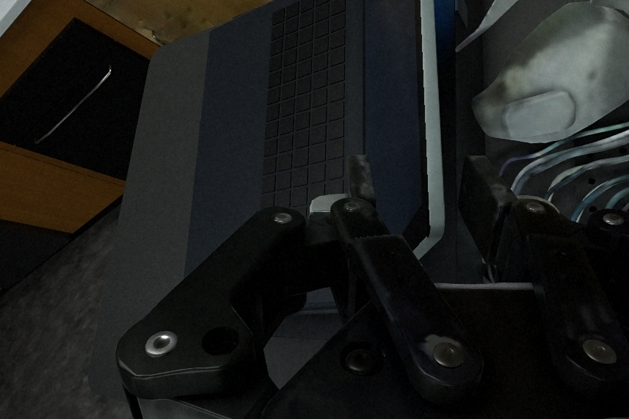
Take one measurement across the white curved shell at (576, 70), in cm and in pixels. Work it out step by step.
Actual size ≈ 9.4 cm
Opposite edges: (538, 25), (611, 111)
Size in pixels = √((611 − 538)² + (111 − 25)²) = 113 px
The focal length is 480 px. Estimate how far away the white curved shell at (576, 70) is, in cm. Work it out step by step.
Distance = focal length × actual size ÷ size in pixels = 480 × 9.4 ÷ 113 = 39.9 cm
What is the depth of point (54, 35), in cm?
143.4
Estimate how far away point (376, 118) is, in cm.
30.7
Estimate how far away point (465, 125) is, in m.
0.44
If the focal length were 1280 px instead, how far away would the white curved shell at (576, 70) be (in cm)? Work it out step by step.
Distance = focal length × actual size ÷ size in pixels = 1280 × 9.4 ÷ 113 = 106.5 cm
